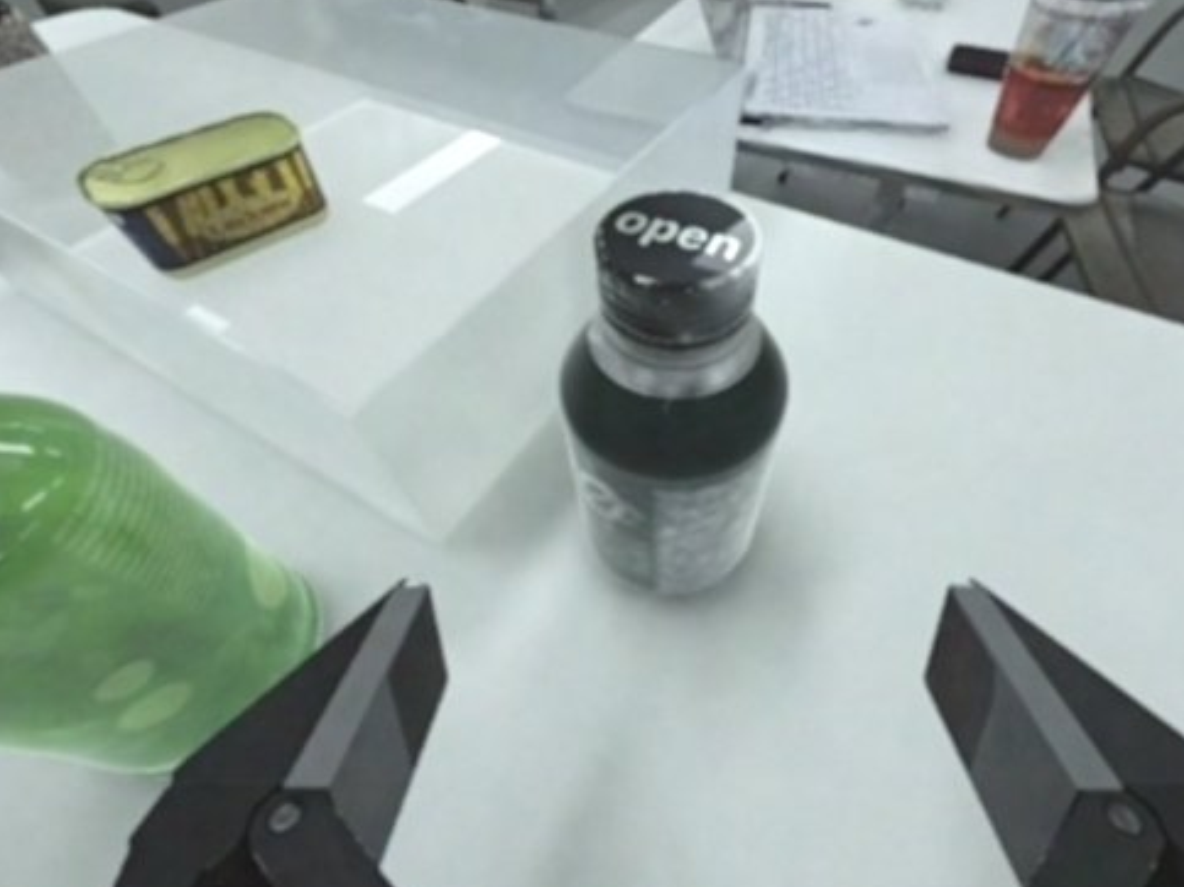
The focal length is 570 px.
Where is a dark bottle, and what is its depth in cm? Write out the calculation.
Position in the image: (694, 496)
Edges: (568, 444), (774, 454)
Span in the image = √((774 − 568)² + (454 − 444)²) = 206 px
Real span ≈ 5.6 cm
Distance = focal length × real span ÷ span in the image = 570 × 5.6 ÷ 206 = 15.5 cm
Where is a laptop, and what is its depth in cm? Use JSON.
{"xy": [795, 55], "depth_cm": 76.2}
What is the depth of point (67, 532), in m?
0.112
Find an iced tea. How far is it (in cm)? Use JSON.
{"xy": [1050, 64], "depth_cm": 53.3}
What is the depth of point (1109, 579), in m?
0.213
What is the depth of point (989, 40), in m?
0.830
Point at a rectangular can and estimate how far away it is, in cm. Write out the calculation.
Position in the image: (145, 189)
Edges: (177, 132), (230, 263)
Span in the image = √((230 − 177)² + (263 − 132)²) = 141 px
Real span ≈ 7.7 cm
Distance = focal length × real span ÷ span in the image = 570 × 7.7 ÷ 141 = 31.1 cm
